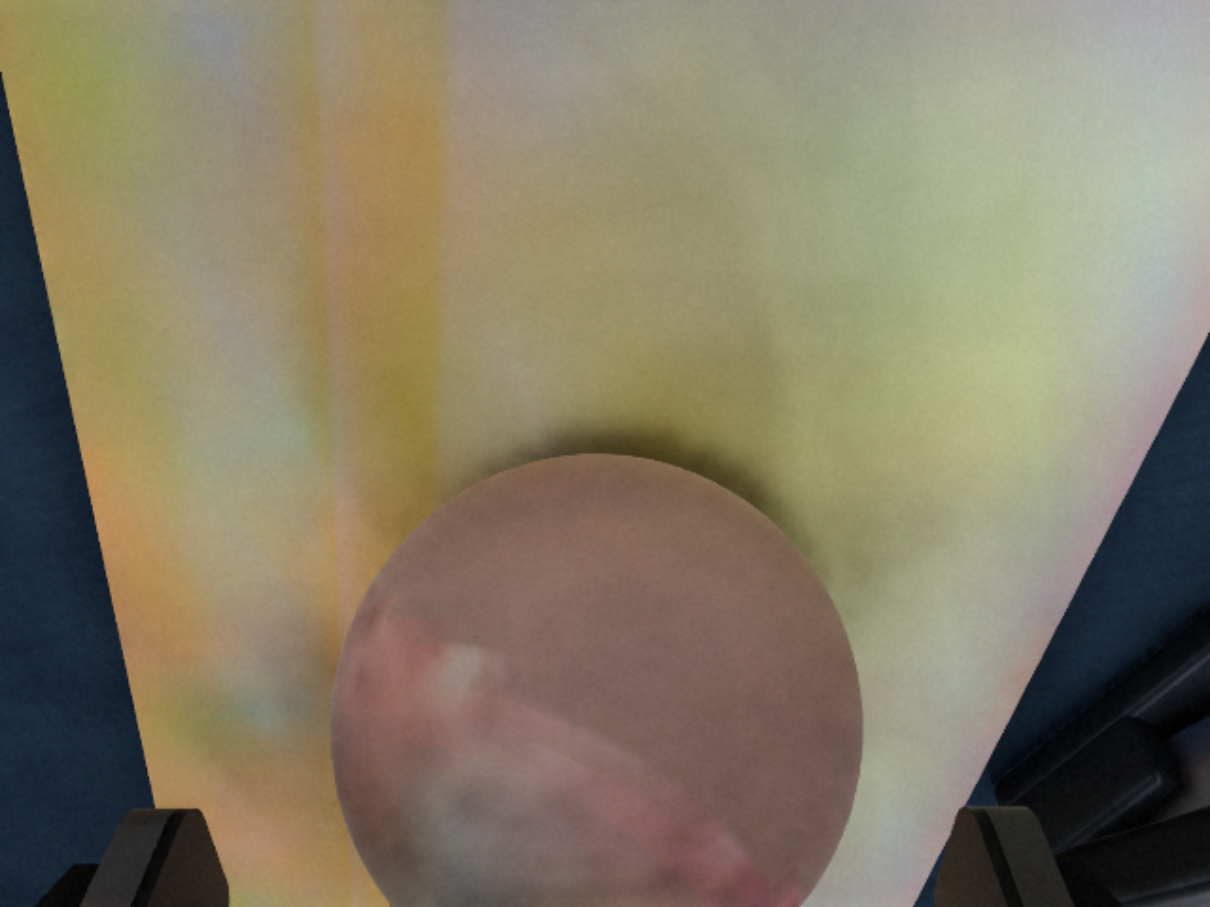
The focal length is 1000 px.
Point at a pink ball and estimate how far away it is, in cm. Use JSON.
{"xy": [545, 760], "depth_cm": 9.2}
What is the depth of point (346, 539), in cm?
14.6
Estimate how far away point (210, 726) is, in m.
0.169
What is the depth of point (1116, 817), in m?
0.164
